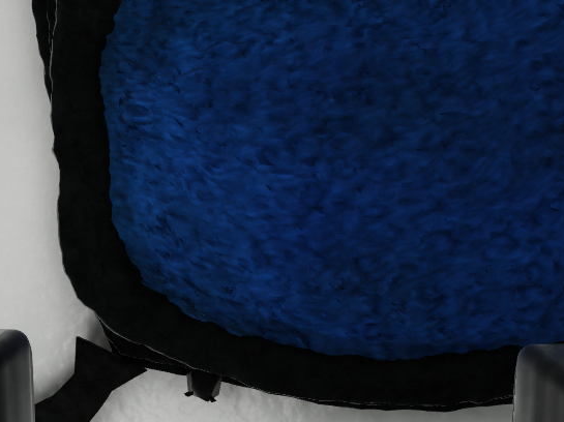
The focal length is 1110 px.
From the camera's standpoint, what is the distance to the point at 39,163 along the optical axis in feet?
0.62

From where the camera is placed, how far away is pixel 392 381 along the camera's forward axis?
0.17m

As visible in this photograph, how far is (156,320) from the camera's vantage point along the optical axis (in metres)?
0.17

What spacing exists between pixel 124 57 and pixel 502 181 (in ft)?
0.21

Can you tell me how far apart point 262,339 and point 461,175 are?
0.04 m

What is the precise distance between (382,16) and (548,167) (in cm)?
3.5

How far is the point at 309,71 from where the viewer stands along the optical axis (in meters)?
0.17

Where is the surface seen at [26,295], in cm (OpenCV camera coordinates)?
(-4.4, 1.4, 19.0)

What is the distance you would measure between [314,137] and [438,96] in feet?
0.07

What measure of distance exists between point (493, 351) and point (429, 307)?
12 millimetres

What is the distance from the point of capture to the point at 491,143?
171mm

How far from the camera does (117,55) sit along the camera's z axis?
17.7cm

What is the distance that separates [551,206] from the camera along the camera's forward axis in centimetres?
17.1

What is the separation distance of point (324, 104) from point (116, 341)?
0.171 ft

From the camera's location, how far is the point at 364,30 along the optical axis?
0.17 metres

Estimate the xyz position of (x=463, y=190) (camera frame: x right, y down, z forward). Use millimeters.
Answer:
(28, -3, 171)

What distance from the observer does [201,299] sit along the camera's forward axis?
6.92 inches

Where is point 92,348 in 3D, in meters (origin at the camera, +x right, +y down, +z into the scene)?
(-0.031, 0.022, 0.183)
